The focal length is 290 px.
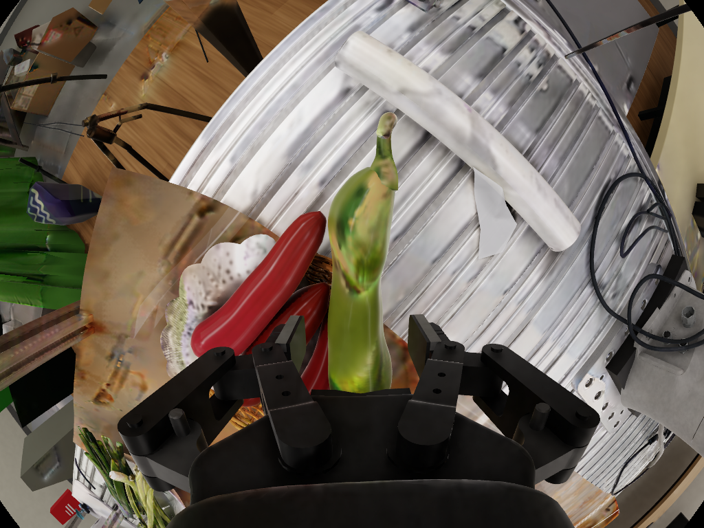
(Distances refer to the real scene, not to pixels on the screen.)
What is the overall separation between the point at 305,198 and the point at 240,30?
48.9 centimetres

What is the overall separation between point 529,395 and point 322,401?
0.06 m

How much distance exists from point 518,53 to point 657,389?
1.418 feet

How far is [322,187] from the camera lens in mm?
247

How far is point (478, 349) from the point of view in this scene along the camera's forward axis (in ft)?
0.91

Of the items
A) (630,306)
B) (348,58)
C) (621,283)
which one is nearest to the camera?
(348,58)

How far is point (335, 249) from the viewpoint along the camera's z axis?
17.6 cm

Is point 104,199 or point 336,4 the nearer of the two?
point 104,199

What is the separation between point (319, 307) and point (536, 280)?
0.729ft

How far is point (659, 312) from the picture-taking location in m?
0.23

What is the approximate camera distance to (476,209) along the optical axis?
250mm

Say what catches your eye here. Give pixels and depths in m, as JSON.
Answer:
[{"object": "white cylinder", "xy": [465, 141], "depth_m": 0.205}, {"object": "red pepper", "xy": [289, 270], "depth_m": 0.197}, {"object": "green pepper", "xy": [348, 321], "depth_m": 0.186}]

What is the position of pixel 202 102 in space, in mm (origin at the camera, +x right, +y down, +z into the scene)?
(-576, -624, 904)

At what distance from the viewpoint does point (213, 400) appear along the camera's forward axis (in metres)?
0.10

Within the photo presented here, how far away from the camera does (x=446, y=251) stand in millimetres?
258

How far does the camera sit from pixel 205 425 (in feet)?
0.26

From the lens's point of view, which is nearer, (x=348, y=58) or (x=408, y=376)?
(x=348, y=58)

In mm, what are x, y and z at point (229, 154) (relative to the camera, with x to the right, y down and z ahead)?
(-113, -101, 240)
